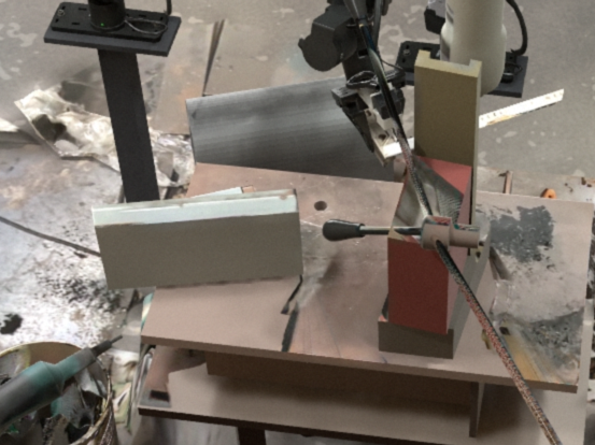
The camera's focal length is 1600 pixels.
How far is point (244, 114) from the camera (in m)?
2.48
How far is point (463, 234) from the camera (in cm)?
191.3
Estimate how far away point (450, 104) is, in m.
1.97
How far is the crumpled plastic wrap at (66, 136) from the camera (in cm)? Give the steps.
True size: about 11.3 cm
Opposite edges: (59, 155), (79, 107)
Size in pixels = sqrt((79 - 59)^2 + (155 - 107)^2) = 52 px
Distance from the camera = focal length * true size / size in pixels = 1600 * 11.3 / 52 = 347.7 cm
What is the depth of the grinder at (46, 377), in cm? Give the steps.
True size: about 6.6 cm
Opposite edges: (38, 362), (57, 397)
Size in pixels = sqrt((57 - 38)^2 + (397 - 362)^2) = 40 px
Distance from the camera = focal length * true size / size in pixels = 1600 * 6.6 / 40 = 264.0 cm
